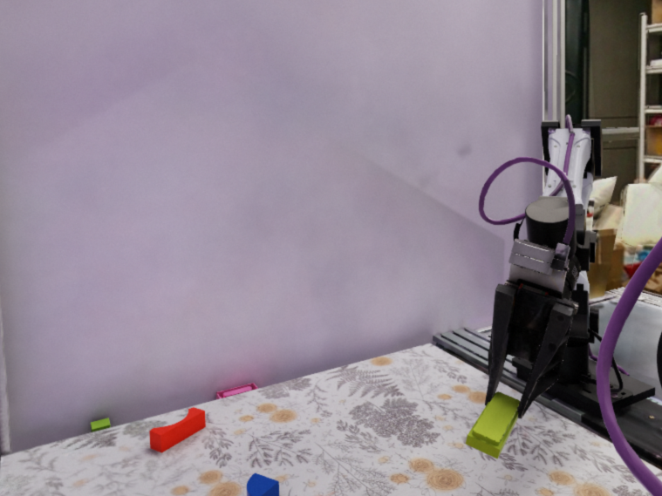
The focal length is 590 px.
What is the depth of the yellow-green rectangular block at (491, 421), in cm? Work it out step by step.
Real size ≈ 3.3 cm
Edges: (479, 415), (510, 431)
Apparent size = √((510 − 479)² + (431 − 415)²) = 35 px
Distance from the camera = focal length × real size ÷ apparent size = 590 × 3.3 ÷ 35 = 55.6 cm
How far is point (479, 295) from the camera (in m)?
1.252
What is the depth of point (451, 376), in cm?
100.6
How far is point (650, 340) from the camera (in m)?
1.134
